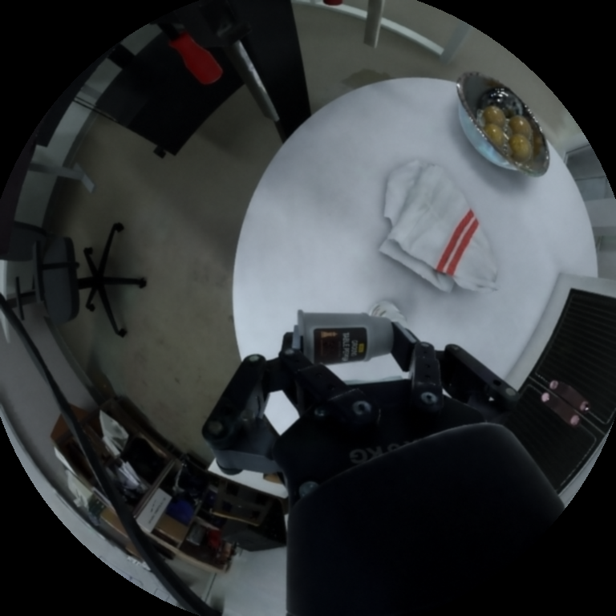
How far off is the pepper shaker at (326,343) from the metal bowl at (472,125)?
36.0 cm

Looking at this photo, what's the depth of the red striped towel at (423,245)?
25.4 cm

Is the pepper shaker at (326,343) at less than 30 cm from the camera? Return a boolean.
True

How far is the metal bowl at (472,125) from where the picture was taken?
18.1 cm

